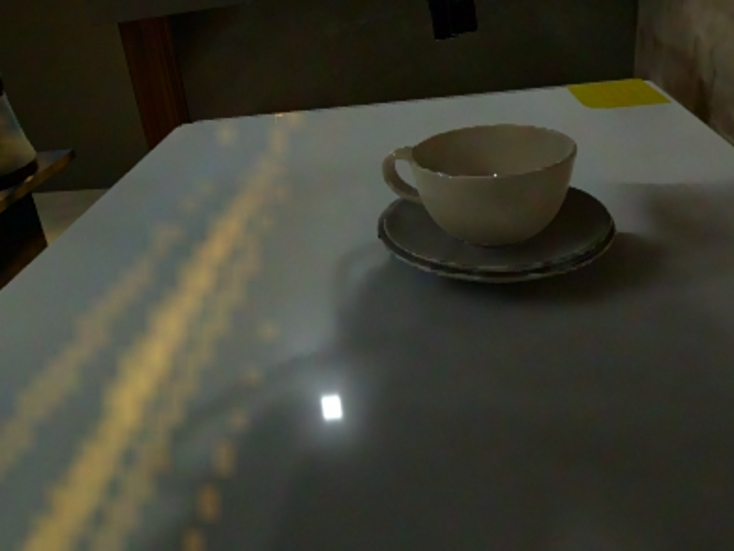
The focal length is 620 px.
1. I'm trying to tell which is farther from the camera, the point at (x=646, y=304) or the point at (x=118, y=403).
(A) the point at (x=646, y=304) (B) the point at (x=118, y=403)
(A)
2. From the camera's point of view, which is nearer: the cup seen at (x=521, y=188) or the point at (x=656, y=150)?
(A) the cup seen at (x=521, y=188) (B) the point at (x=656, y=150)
(A)
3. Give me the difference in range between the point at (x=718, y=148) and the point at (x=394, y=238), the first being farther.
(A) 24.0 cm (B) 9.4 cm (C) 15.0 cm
(C)
